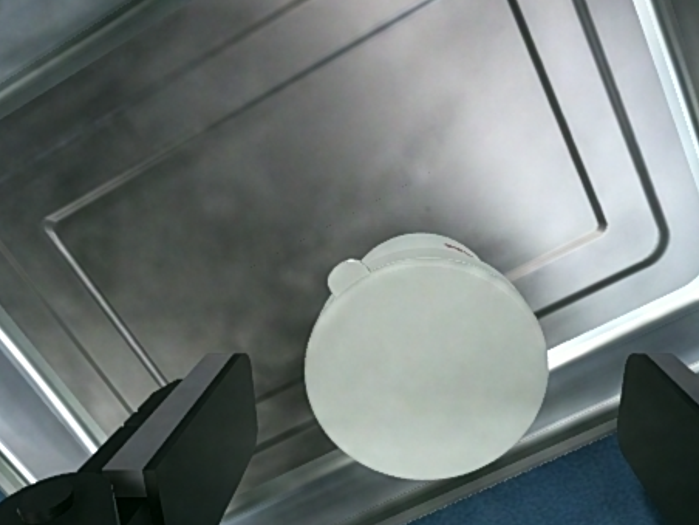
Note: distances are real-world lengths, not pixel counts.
Measured point to point, the point at (449, 350) and the point at (260, 248) are 73 mm apart.
Measured point to point, the point at (122, 3) and the point at (642, 231) are 155 mm apart.
Measured point to point, the point at (466, 174) and the point at (450, 358) are 61 mm apart.
The difference in camera distance, the point at (642, 231) minus the point at (450, 358), is 36 mm.
